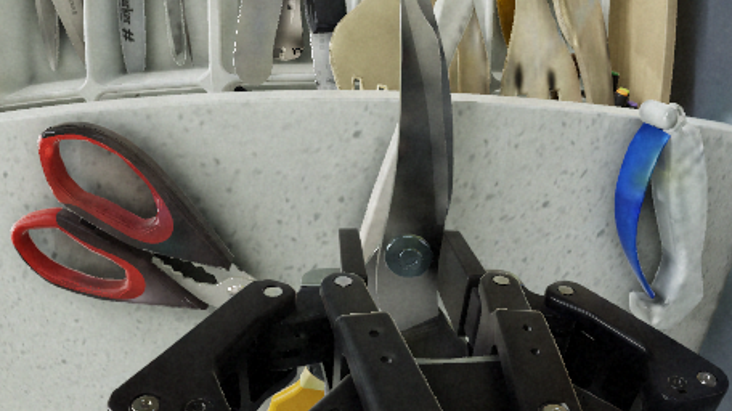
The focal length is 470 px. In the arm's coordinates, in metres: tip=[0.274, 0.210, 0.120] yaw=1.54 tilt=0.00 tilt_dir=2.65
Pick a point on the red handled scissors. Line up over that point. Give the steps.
Red handled scissors: pixel (178, 223)
Spot straight below the gripper: (382, 214)
Gap right in the picture: about -0.093 m
Gap up in the picture: about -0.008 m
Picture right, in the arm's axes = (cos(yaw), sin(yaw)) = (cos(1.54), sin(1.54)) = (0.031, 1.000)
Picture up, in the arm's axes = (-sin(yaw), cos(yaw)) = (-1.000, 0.031)
Move = gap right * picture right + gap up * picture up = -0.093 * (0.031, 1.000) + (-0.008) * (-1.000, 0.031) = (0.005, -0.093) m
Target = tip + move = (0.274, 0.210) + (0.005, -0.093) = (0.279, 0.117) m
Distance to move = sqrt(0.005^2 + (-0.093)^2) = 0.093 m
Lined up before the move (within 0.02 m)? 0.093 >= 0.02, so no
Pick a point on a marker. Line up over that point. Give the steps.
Marker: pixel (134, 24)
Spot straight below the gripper: (382, 214)
Gap right in the picture: about -0.171 m
Gap up in the picture: about 0.091 m
Picture right, in the arm's axes = (cos(yaw), sin(yaw)) = (cos(1.54), sin(1.54)) = (0.031, 1.000)
Picture up, in the arm's axes = (-sin(yaw), cos(yaw)) = (-1.000, 0.031)
Move = gap right * picture right + gap up * picture up = -0.171 * (0.031, 1.000) + 0.091 * (-1.000, 0.031) = (-0.096, -0.168) m
Target = tip + move = (0.274, 0.210) + (-0.096, -0.168) = (0.178, 0.042) m
Distance to move = sqrt((-0.096)^2 + (-0.168)^2) = 0.193 m
Lined up before the move (within 0.02 m)? 0.193 >= 0.02, so no
